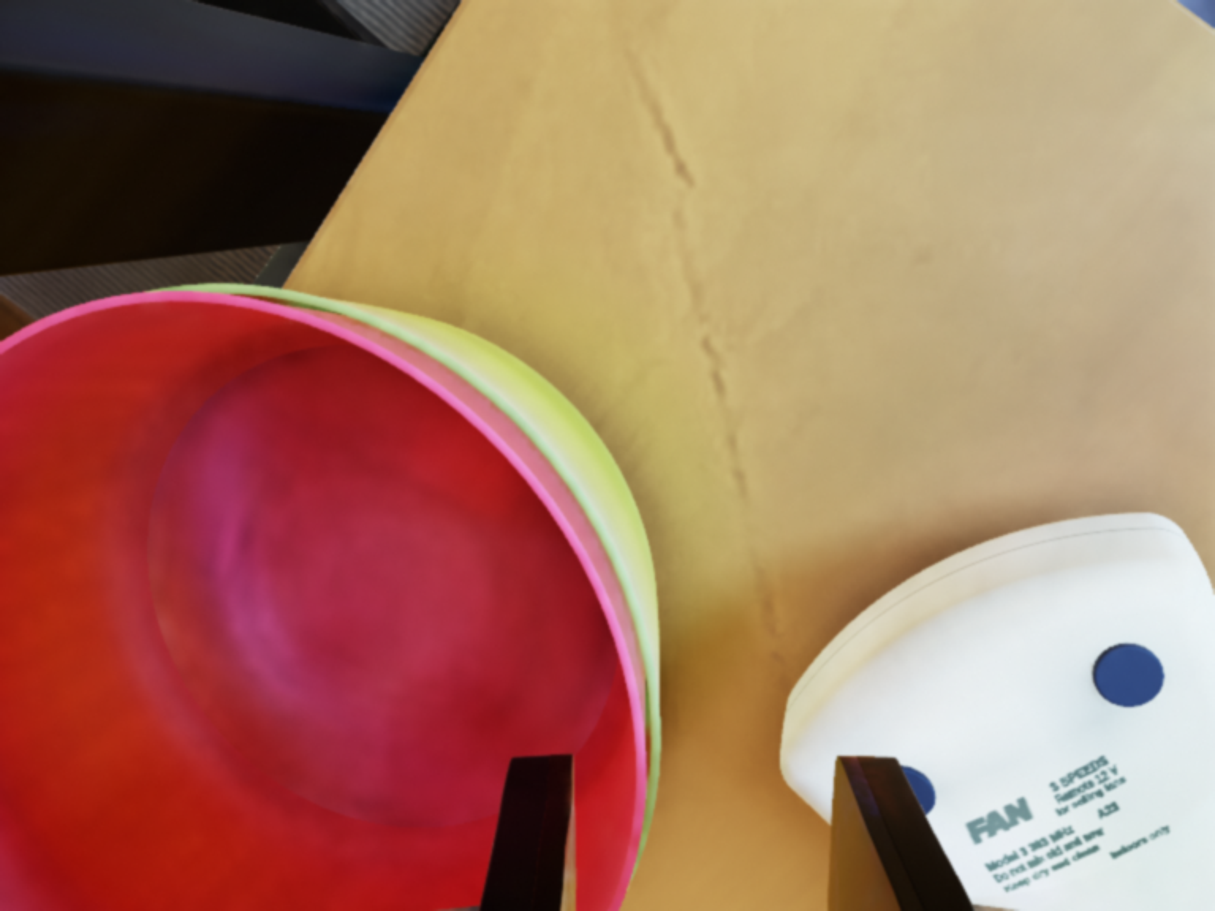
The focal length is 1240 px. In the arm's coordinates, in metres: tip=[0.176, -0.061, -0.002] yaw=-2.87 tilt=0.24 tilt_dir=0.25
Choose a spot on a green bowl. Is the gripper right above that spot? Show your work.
Green bowl: pixel (632, 554)
Where the gripper would land: (772, 617)
Gap right in the image ≈ -0.016 m
Gap up in the image ≈ 0.021 m
Image right, in the arm's axes = (cos(yaw), sin(yaw)) = (cos(-2.87), sin(-2.87)) = (-0.963, -0.268)
Image up, in the arm's axes = (-sin(yaw), cos(yaw)) = (0.268, -0.963)
Move = gap right × image right + gap up × image up = -0.016 × (-0.963, -0.268) + 0.021 × (0.268, -0.963) = (0.021, -0.016) m
New position = tip + move = (0.176, -0.061) + (0.021, -0.016) = (0.197, -0.077) m
Distance to move = √(0.021² + (-0.016)²) = 0.026 m
Lined up (within 0.02 m)? 0.026 ≥ 0.02, so no
